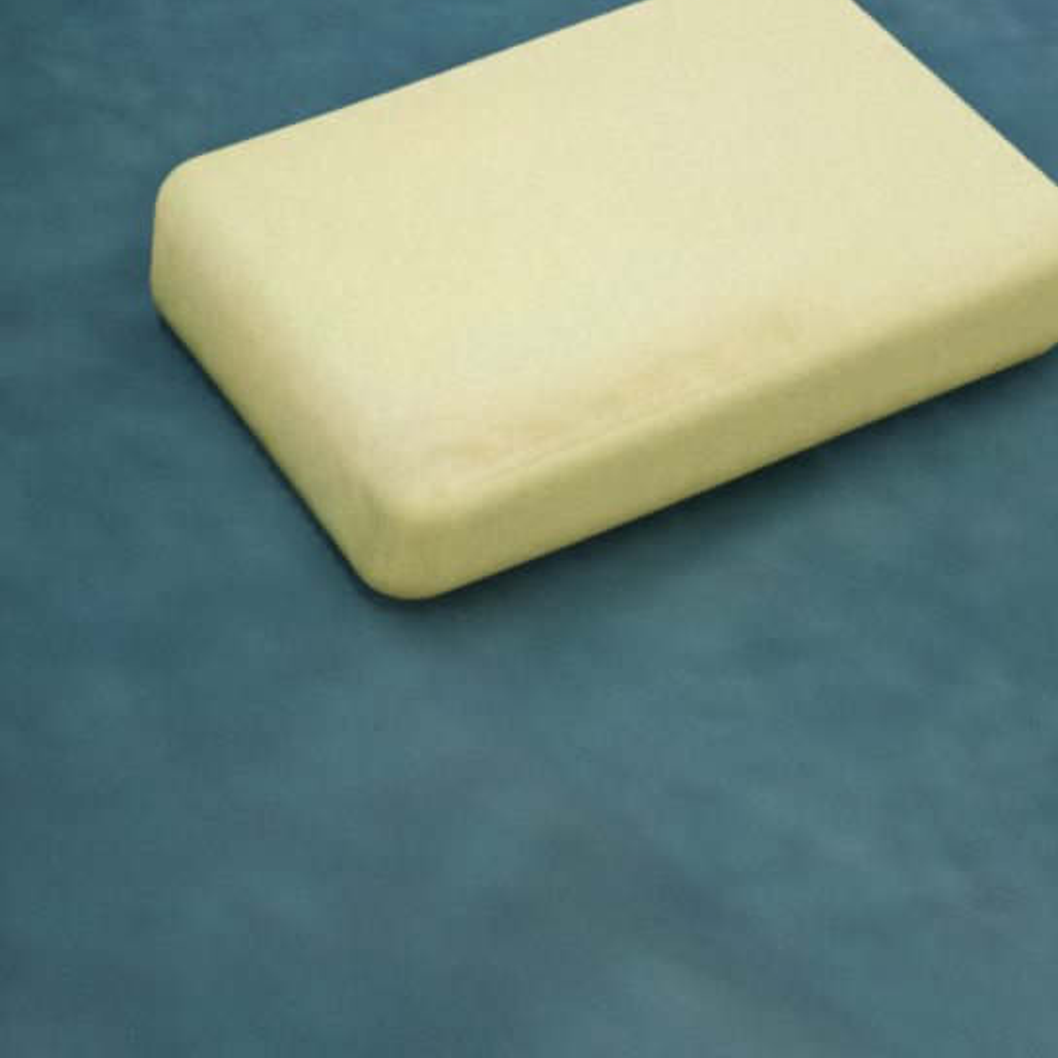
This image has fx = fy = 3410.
### the yellow sponge at [531, 286], width
Use mm.
101

### What's the z-distance of the yellow sponge at [531, 286] from the camera? Use mm.
411

